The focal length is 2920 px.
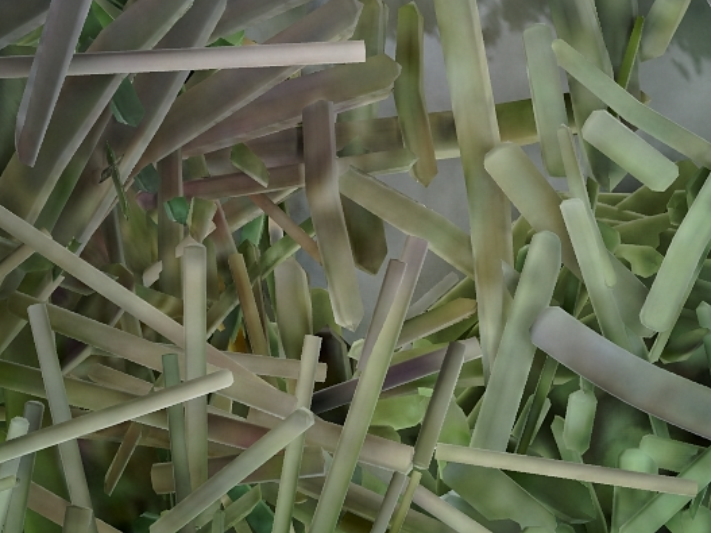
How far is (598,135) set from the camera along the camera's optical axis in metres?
0.588

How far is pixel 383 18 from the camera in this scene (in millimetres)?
623

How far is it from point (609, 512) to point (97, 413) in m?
0.180

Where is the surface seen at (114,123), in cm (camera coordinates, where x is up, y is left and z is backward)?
(2.8, 4.7, -56.3)

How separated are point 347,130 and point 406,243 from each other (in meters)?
0.120

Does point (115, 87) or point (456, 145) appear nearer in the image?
point (115, 87)

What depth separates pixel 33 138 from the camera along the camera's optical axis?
47.9cm

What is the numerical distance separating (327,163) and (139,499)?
0.081m

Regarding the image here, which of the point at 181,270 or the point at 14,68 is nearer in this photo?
the point at 14,68

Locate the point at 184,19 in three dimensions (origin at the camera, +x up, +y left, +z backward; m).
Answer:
(0.049, 0.034, -0.583)

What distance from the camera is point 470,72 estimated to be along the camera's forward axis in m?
0.613

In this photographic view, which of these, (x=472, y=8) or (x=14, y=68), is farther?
(x=472, y=8)

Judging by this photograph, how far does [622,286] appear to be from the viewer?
58.5 cm

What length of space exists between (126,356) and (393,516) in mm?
96

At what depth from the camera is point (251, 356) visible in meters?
0.565

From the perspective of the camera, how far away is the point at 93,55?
50.9 centimetres

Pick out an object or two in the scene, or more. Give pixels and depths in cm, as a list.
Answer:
- cut green plant stem (538, 275): 58.7 cm

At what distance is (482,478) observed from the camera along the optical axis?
22.77 inches
